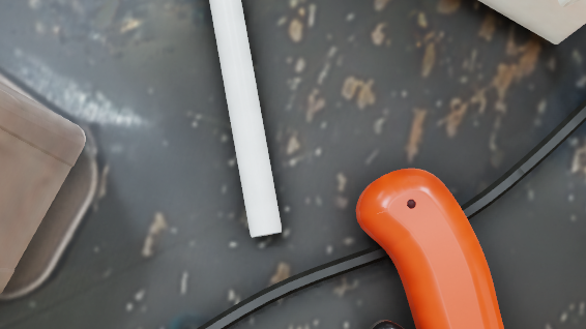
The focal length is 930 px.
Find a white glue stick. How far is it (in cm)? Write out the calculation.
Location: (232, 16)
Endpoints: (220, 63), (251, 58)
Apparent size = sqrt((251 - 220)^2 + (63 - 58)^2) = 31 px
Actual size ≈ 1.0 cm
Distance from the camera = focal length * actual size / apparent size = 930 * 1.0 / 31 = 30.0 cm
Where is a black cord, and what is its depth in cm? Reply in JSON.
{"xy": [269, 294], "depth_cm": 29.8}
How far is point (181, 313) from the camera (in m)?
0.302
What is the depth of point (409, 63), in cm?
31.1
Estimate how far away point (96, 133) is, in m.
0.308
